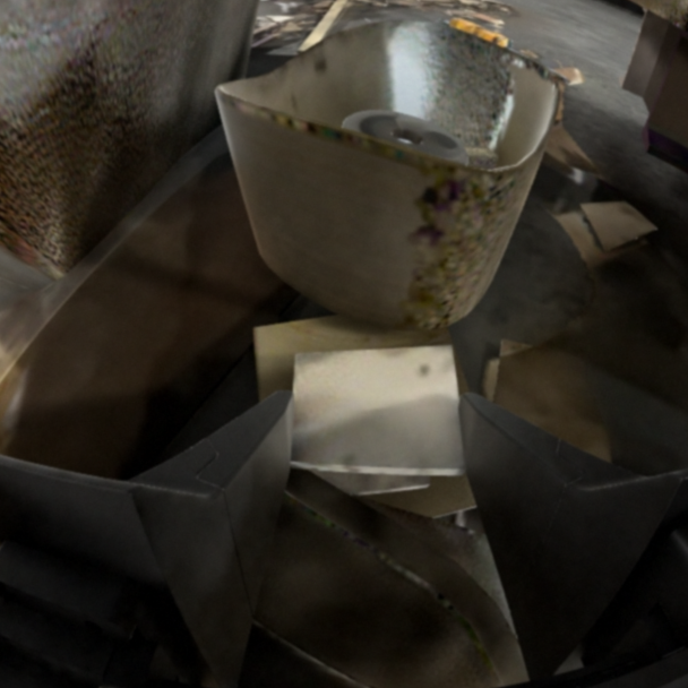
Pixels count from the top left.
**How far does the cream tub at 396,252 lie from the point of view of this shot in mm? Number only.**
112

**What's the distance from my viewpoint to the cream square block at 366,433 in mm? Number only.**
106

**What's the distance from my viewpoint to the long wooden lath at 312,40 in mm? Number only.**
367

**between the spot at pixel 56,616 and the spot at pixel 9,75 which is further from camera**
spot at pixel 9,75

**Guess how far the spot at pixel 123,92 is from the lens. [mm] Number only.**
123

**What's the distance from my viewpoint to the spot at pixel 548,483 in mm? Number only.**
64

